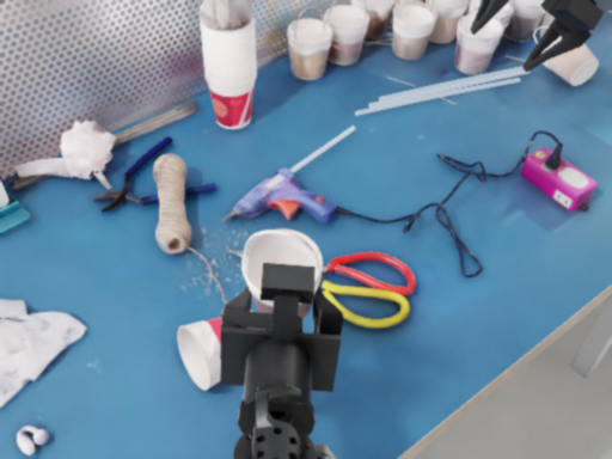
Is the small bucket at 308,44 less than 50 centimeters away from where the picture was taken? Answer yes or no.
No

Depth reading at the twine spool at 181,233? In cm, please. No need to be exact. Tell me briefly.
Around 91 centimeters.

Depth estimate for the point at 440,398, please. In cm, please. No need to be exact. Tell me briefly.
82 centimeters or so.

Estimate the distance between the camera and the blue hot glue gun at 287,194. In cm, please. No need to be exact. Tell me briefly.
99 centimeters from the camera.

